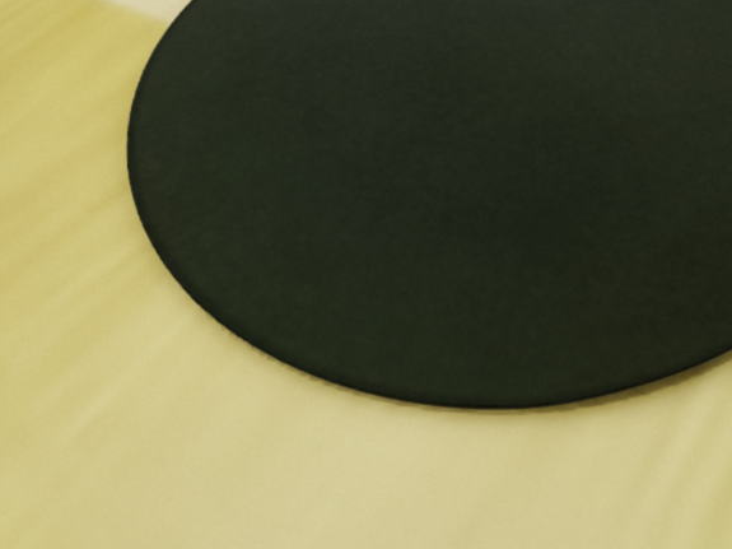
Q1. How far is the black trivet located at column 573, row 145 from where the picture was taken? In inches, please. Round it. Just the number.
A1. 7

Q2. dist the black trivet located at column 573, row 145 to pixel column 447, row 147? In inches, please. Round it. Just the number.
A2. 1

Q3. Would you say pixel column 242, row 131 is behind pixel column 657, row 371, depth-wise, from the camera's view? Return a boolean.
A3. true

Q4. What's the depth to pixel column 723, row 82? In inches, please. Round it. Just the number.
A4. 7

